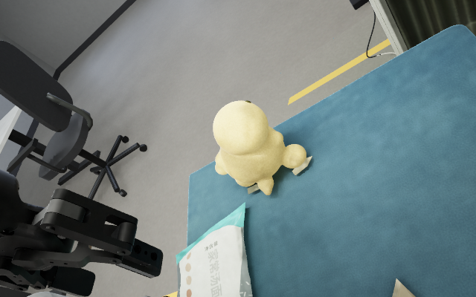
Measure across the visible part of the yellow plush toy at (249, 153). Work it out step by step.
Physical size ≈ 11.3 cm
Opposite edges: (229, 175), (272, 128)
Size in pixels = sqrt((272 - 229)^2 + (175 - 128)^2) = 64 px
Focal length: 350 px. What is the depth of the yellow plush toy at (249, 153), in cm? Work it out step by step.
Distance from the camera = focal length * physical size / size in pixels = 350 * 11.3 / 64 = 61.8 cm
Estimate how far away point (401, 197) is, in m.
0.486
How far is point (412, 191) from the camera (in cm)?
48.1
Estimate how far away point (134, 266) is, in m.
0.259
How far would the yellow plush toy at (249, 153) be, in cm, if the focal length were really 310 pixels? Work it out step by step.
Distance from the camera = focal length * physical size / size in pixels = 310 * 11.3 / 64 = 54.7 cm
